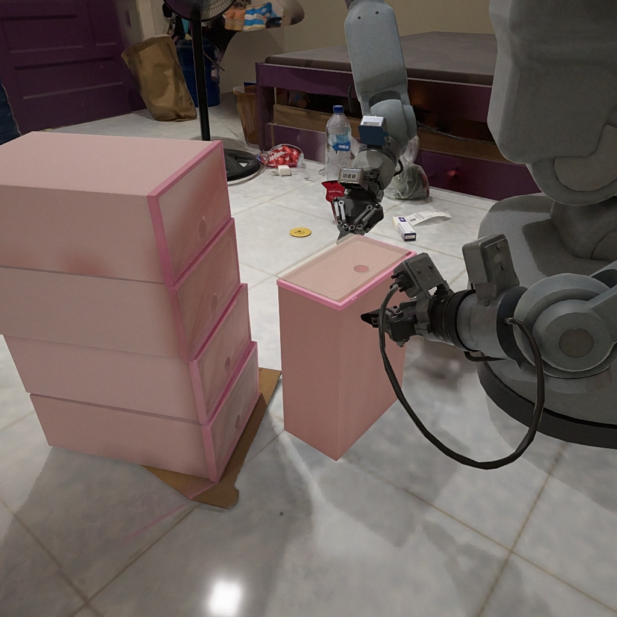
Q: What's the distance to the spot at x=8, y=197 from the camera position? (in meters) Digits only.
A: 0.599
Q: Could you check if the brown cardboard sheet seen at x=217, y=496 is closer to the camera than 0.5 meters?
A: No
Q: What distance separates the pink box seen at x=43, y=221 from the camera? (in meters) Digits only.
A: 0.607
